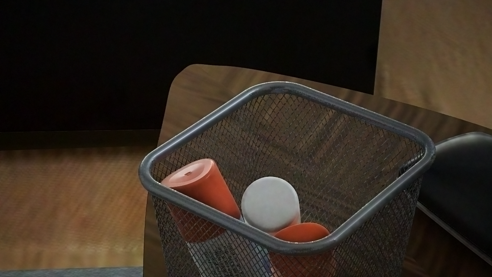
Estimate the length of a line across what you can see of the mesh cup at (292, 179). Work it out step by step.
True span: about 11.5 cm
Edges: (139, 179), (421, 179)
Apparent span = 421 - 139 = 282 px
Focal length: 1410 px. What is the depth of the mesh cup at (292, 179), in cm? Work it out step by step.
Distance from the camera = focal length * true span / apparent span = 1410 * 11.5 / 282 = 57.5 cm
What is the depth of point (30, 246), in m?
2.160
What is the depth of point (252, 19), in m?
2.270
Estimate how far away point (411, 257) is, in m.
0.701
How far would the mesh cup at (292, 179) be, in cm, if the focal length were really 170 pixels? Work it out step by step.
Distance from the camera = focal length * true span / apparent span = 170 * 11.5 / 282 = 6.9 cm
